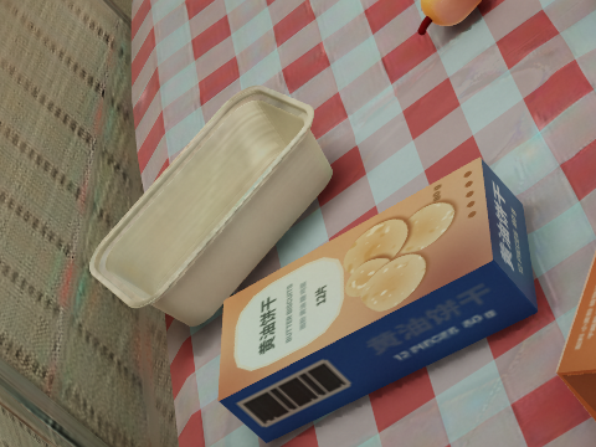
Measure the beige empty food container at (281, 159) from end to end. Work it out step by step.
True size ≈ 18.3 cm
Edges: (131, 307), (309, 105)
Apparent size = sqrt((309 - 131)^2 + (307 - 105)^2) = 269 px
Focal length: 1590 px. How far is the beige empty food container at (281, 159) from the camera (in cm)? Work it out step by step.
Distance from the camera = focal length * true size / apparent size = 1590 * 18.3 / 269 = 108.2 cm
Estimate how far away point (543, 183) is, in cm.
94.4
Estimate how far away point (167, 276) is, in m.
1.156
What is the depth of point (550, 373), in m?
0.832
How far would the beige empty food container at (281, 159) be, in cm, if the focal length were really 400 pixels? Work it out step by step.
Distance from the camera = focal length * true size / apparent size = 400 * 18.3 / 269 = 27.2 cm
